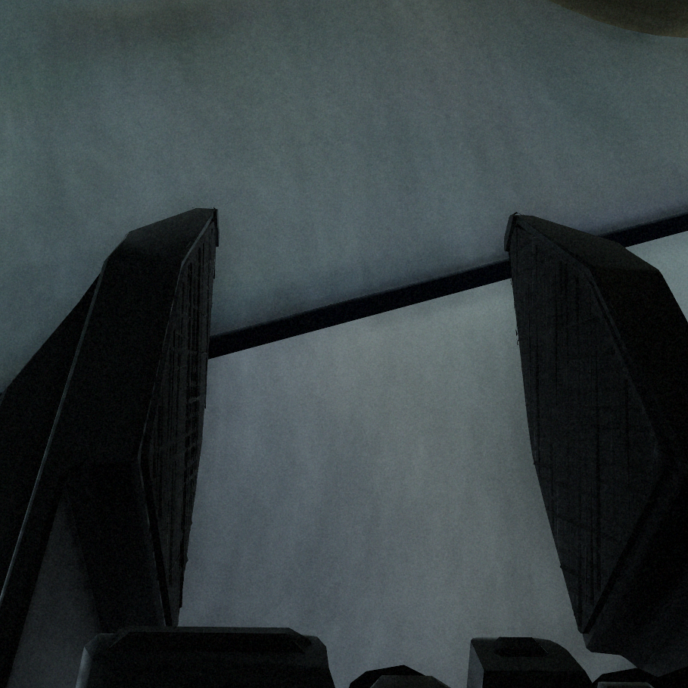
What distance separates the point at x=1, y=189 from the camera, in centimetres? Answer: 12.8 centimetres
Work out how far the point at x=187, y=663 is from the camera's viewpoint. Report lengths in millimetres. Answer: 32 millimetres
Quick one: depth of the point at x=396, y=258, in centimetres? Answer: 13.4 centimetres
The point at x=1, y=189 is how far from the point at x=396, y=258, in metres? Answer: 0.065 metres
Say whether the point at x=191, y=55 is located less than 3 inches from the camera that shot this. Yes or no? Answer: No
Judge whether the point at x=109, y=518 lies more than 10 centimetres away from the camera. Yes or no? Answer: No
